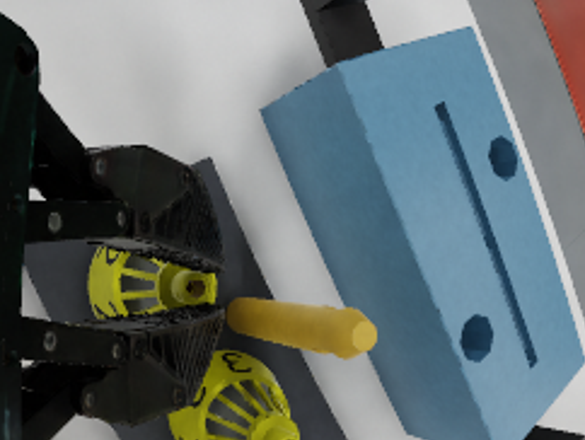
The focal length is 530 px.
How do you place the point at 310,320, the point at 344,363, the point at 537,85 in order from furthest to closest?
the point at 537,85
the point at 344,363
the point at 310,320

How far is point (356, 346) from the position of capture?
188 mm

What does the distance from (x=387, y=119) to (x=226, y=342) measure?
5.74 inches

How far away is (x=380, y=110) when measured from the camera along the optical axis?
254 millimetres

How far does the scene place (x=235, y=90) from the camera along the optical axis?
31.8 cm

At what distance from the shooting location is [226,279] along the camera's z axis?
0.953 feet

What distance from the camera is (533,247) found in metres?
0.302

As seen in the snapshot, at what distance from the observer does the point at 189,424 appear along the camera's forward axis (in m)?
0.250

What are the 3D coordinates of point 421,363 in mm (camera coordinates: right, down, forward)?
(73, 84, 295)

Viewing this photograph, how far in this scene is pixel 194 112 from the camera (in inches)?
11.99

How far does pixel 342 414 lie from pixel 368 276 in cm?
10.1

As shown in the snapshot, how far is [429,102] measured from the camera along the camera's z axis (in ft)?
0.885

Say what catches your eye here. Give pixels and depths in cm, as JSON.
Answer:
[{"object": "blue rectangular box", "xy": [431, 136], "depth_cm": 26.9}]

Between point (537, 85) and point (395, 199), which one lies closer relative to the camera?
point (395, 199)

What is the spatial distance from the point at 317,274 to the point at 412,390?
0.095 meters

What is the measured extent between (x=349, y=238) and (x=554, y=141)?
176.2 centimetres

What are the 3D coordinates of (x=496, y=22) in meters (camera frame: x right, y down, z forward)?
(0.686, -0.697, 1.671)

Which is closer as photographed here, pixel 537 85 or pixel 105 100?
pixel 105 100
